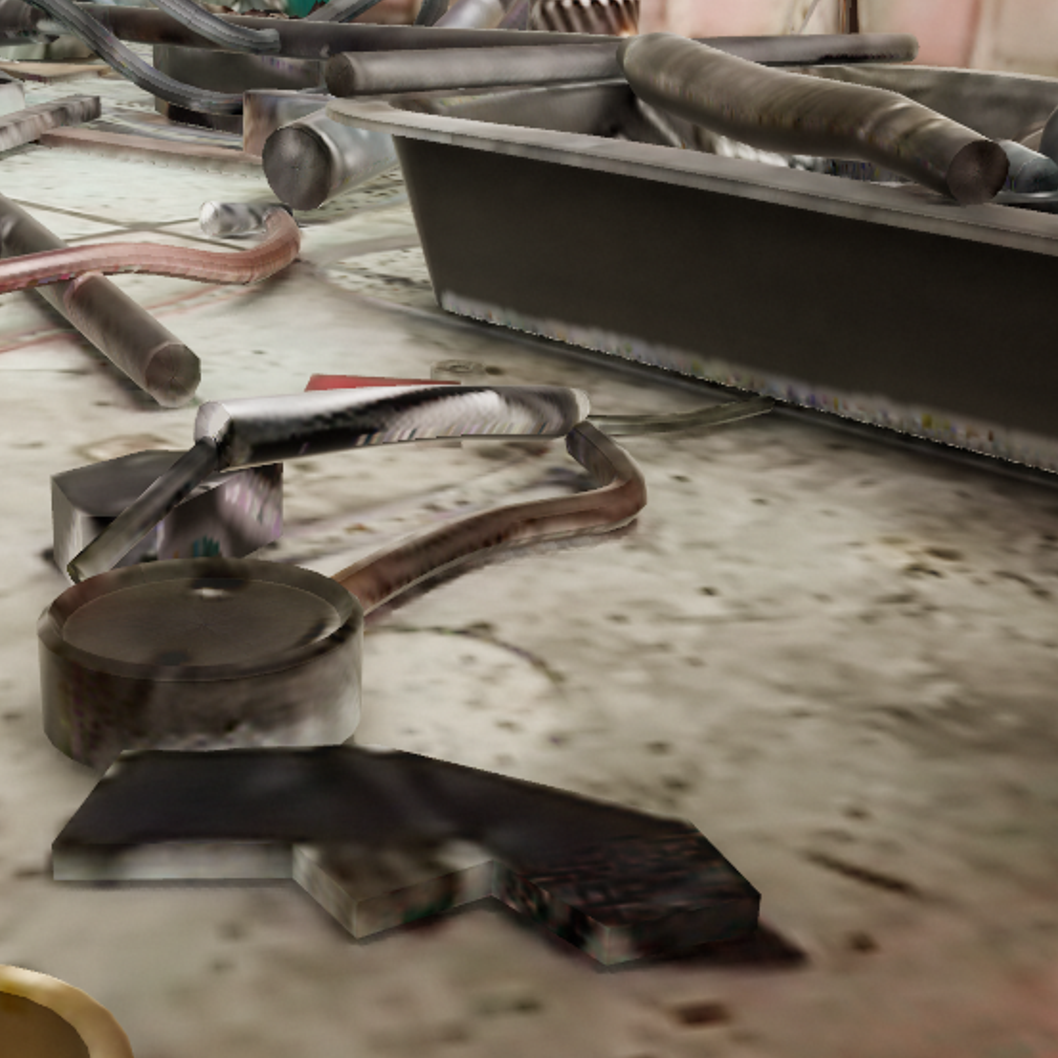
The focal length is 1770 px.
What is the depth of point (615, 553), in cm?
23.3
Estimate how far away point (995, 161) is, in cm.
25.1
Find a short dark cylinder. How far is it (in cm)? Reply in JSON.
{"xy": [121, 666], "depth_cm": 16.6}
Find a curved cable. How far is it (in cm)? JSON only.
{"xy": [161, 87], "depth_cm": 52.0}
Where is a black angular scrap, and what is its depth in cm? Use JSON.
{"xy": [571, 867], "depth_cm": 15.2}
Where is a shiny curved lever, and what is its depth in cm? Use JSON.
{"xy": [96, 532], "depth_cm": 20.4}
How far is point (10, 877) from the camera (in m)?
0.154
